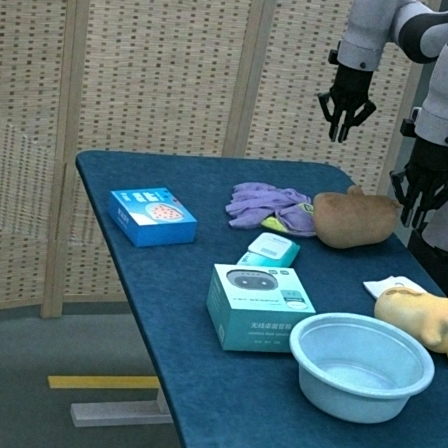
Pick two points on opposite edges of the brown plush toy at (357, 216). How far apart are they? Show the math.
Physical span ≈ 13.9 cm
Edges: (353, 185), (362, 245)
Span in pixels = √((362 − 353)² + (245 − 185)²) = 61 px
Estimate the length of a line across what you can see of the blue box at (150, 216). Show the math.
Physical span ≈ 17.1 cm
Edges: (113, 219), (191, 214)
Span in pixels = √((191 − 113)² + (219 − 214)²) = 78 px
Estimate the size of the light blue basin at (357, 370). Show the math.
Physical span ≈ 23.9 cm
Edges: (289, 346), (422, 390)
Span in pixels = √((422 − 289)² + (390 − 346)²) = 140 px
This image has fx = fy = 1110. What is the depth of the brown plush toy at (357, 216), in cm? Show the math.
Distance = focal length × physical span / span in pixels = 1110 × 13.9 / 61 = 252.9 cm
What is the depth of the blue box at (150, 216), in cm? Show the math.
Distance = focal length × physical span / span in pixels = 1110 × 17.1 / 78 = 243.3 cm
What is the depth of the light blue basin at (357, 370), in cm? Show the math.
Distance = focal length × physical span / span in pixels = 1110 × 23.9 / 140 = 189.5 cm
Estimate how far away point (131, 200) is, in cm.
243.4
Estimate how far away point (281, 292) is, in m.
2.112
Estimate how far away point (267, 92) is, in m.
3.229
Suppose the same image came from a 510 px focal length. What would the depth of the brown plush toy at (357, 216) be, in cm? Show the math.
Distance = focal length × physical span / span in pixels = 510 × 13.9 / 61 = 116.2 cm
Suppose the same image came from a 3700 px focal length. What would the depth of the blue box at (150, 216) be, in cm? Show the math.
Distance = focal length × physical span / span in pixels = 3700 × 17.1 / 78 = 811.2 cm
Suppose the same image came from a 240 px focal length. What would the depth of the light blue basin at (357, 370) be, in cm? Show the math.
Distance = focal length × physical span / span in pixels = 240 × 23.9 / 140 = 41.0 cm
